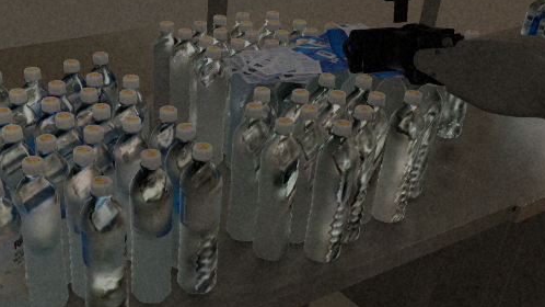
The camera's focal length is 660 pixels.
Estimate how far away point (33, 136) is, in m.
1.098
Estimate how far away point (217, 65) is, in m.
1.286
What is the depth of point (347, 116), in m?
1.123
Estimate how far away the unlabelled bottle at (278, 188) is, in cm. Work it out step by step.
Actual size ≈ 6.1 cm
Edges: (258, 187), (296, 190)
Size in pixels = √((296 - 258)² + (190 - 187)²) = 38 px
Distance from the camera = focal length × actual size / size in pixels = 660 × 6.1 / 38 = 105.9 cm
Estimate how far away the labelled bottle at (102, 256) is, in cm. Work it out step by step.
Actual size ≈ 6.1 cm
Edges: (82, 257), (127, 256)
Size in pixels = √((127 - 82)² + (257 - 256)²) = 45 px
Distance from the camera = focal length × actual size / size in pixels = 660 × 6.1 / 45 = 89.5 cm
